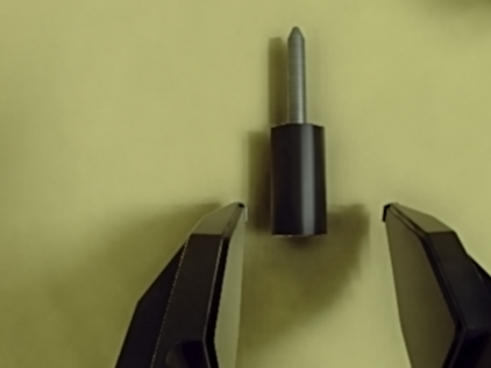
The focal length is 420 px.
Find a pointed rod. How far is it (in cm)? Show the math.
Position in the image: (305, 178)
Edge pixels: (270, 131), (324, 131)
Apparent size = 324 − 270 = 54 px
Physical size ≈ 1.4 cm
Distance from the camera = focal length × physical size ÷ apparent size = 420 × 1.4 ÷ 54 = 10.9 cm
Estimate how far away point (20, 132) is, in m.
0.118
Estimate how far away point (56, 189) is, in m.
0.115
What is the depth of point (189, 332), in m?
0.054
